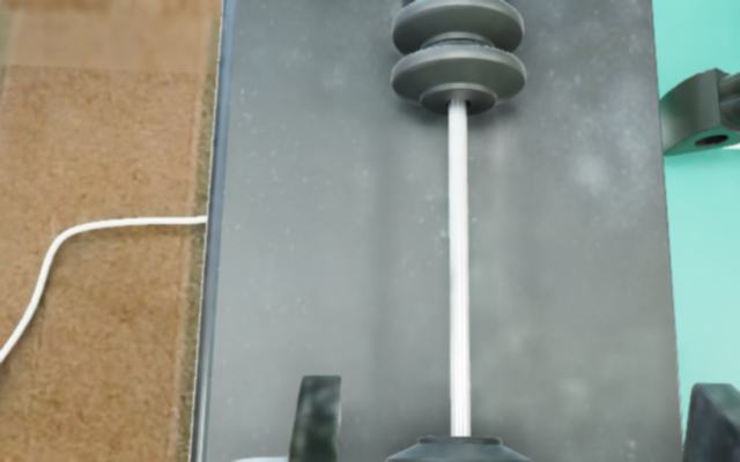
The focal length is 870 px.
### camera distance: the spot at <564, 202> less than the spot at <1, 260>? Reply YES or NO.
YES

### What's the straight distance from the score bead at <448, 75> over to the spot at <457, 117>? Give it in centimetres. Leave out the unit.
1.1

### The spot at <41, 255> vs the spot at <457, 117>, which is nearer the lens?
spot at <457, 117>

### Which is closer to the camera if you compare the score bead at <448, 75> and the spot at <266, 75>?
score bead at <448, 75>

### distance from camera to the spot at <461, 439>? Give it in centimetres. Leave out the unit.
17.7

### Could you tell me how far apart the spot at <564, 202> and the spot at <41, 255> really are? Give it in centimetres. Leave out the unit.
97.4

